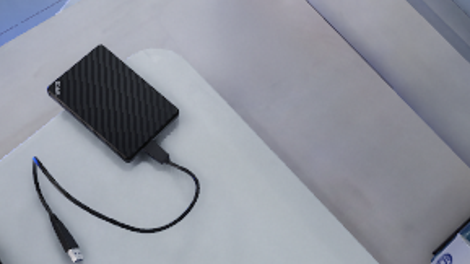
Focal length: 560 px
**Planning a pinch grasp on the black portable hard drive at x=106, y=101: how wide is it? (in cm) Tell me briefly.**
8.2 centimeters, roughly.

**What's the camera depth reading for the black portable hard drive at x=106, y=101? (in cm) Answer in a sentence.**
It's roughly 58.9 centimeters from the lens.

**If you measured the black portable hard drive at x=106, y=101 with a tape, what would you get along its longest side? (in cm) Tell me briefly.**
Roughly 11.7 centimeters at its longest.

